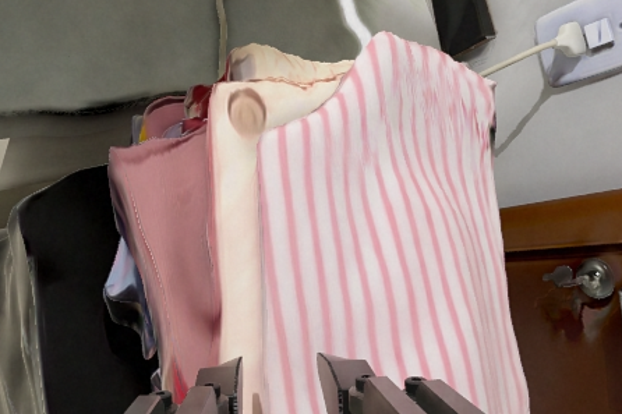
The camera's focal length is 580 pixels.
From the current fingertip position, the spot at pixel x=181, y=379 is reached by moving 4.2 centimetres left, 1.8 centimetres down and 3.6 centimetres forward.
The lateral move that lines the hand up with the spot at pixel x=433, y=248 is 7.5 centimetres right.
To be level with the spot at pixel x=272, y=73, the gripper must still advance 4.7 centimetres.
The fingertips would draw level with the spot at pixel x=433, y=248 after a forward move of 5.2 centimetres.
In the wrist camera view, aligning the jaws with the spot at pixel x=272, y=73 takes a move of 0.1 centimetres left and 12.1 centimetres up.
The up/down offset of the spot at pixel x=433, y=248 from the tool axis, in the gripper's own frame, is 3.8 centimetres up.
